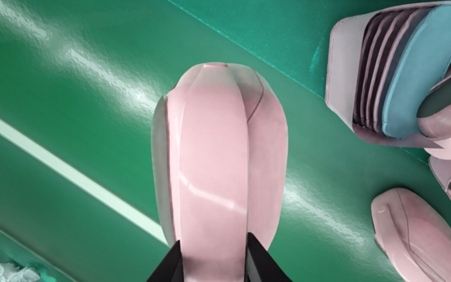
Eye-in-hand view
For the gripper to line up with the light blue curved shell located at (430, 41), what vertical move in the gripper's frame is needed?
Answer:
0.066 metres up
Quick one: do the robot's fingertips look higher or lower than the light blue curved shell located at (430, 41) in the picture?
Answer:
lower
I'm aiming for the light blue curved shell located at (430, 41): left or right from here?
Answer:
right
